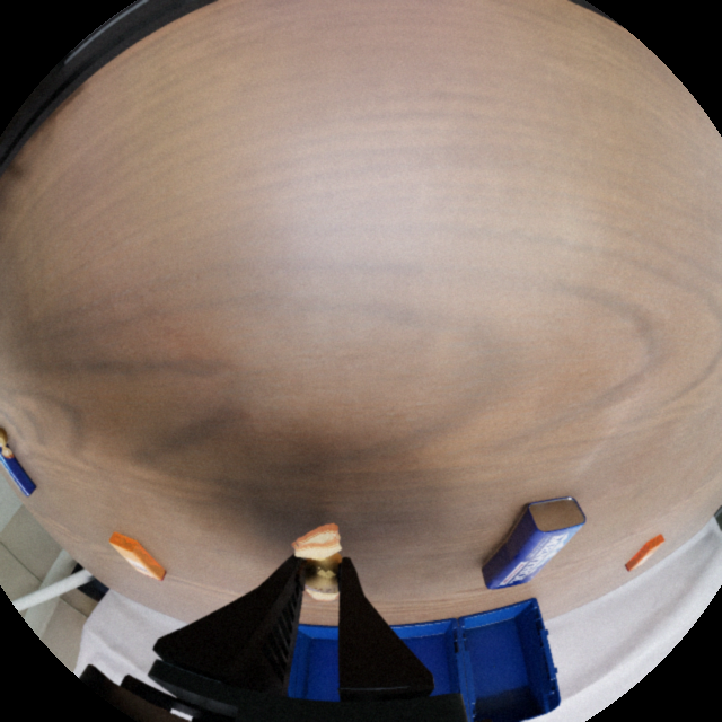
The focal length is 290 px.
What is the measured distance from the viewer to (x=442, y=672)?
0.207m

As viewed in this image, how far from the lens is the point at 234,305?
0.092 meters

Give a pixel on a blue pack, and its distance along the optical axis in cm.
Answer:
(533, 539), 11.8 cm

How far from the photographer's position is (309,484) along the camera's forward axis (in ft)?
0.414

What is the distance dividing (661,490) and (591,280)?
0.250 metres

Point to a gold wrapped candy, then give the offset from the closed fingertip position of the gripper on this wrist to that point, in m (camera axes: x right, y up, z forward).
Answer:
(319, 577), offset (0.000, 0.001, -0.010)

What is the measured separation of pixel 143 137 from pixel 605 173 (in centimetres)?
17.1

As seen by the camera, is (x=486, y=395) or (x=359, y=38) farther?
(x=486, y=395)

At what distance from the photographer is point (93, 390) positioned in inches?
4.35

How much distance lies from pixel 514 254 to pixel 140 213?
5.23 inches

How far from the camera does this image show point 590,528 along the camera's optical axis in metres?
0.157

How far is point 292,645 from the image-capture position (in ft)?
0.243

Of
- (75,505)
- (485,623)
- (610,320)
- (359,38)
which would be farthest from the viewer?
(485,623)

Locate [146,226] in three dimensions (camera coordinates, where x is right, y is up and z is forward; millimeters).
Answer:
(-78, 49, 79)

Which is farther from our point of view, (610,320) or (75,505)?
(75,505)

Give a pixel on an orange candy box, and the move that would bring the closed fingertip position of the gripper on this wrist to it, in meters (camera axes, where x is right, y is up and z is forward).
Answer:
(147, 569), offset (-0.197, -0.117, 0.075)

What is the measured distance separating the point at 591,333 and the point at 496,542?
14.2 centimetres

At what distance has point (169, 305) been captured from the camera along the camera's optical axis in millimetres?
92

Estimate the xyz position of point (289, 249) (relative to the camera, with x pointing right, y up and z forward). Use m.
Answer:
(-0.022, 0.034, 0.084)

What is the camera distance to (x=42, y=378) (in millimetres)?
110
